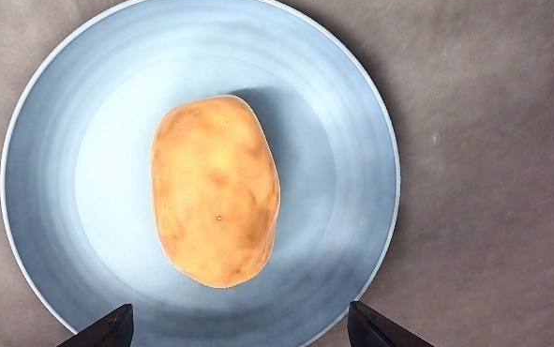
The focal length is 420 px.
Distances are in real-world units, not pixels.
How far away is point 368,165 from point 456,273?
0.101 m

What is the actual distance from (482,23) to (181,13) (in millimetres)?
167

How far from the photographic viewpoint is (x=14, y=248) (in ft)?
0.626

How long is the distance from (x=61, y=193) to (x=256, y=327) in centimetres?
13.2

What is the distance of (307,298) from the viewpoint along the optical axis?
0.803ft

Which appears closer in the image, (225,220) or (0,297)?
(225,220)

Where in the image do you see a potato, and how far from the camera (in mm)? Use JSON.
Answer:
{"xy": [218, 194], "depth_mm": 171}

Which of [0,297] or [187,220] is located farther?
[0,297]

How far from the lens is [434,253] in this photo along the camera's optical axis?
0.267 metres

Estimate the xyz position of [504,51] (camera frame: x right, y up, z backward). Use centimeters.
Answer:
(13.0, 7.0, -24.9)

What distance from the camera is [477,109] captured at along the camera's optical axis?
0.253 metres

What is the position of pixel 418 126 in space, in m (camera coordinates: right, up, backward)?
(0.082, 0.027, -0.248)

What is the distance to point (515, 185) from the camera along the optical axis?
0.879ft

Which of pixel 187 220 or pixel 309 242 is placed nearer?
pixel 187 220

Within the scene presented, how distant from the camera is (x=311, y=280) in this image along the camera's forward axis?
246 mm

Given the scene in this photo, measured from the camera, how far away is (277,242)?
0.790 ft

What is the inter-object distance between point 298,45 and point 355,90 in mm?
37

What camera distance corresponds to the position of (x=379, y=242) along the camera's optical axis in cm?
23.1
